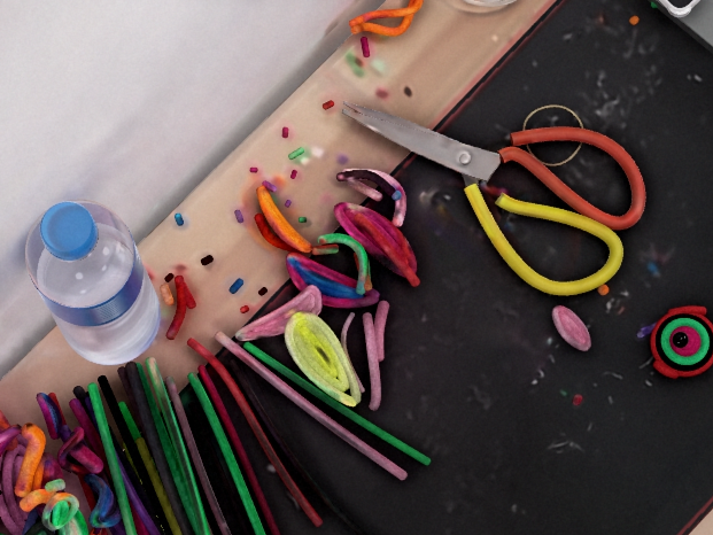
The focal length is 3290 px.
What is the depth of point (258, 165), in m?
2.079
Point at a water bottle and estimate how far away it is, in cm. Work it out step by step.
Location: (93, 305)
Endpoints: (47, 306), (141, 259)
Size in the image = √((141 − 47)² + (306 − 259)²) = 105 px
Actual size ≈ 6.1 cm
Distance = focal length × actual size / size in the image = 3290 × 6.1 / 105 = 191.1 cm
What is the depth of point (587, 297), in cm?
205.2
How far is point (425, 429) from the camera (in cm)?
203.4
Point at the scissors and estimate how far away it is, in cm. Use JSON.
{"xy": [424, 144], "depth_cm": 206.6}
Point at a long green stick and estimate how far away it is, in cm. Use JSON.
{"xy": [128, 517], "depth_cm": 198.6}
